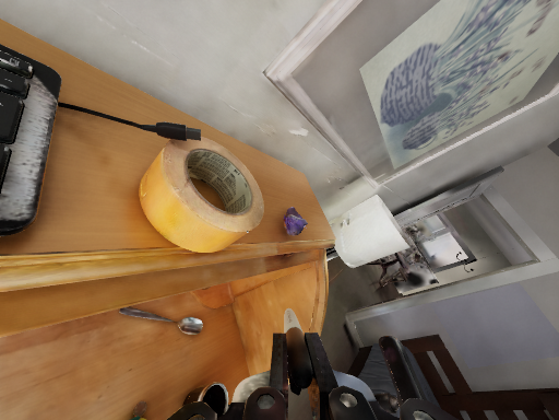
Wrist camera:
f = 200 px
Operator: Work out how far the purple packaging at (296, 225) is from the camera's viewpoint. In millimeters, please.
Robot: 322 mm
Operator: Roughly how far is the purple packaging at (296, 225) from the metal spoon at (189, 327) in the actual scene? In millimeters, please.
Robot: 455 mm
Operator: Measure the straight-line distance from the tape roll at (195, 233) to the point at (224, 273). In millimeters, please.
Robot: 116 mm
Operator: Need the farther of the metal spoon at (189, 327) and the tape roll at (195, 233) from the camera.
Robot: the metal spoon
